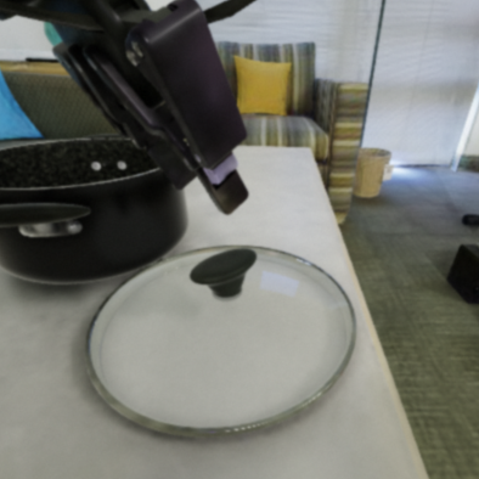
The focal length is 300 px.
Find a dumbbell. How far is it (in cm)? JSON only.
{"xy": [474, 271], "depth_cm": 98.2}
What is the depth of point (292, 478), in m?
0.178
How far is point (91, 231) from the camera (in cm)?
29.0
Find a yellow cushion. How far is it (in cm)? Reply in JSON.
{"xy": [255, 84], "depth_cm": 146.8}
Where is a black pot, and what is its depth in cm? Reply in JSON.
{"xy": [21, 212], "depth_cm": 21.9}
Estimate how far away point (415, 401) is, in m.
0.709
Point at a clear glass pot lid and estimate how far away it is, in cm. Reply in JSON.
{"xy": [176, 343], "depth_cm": 22.3}
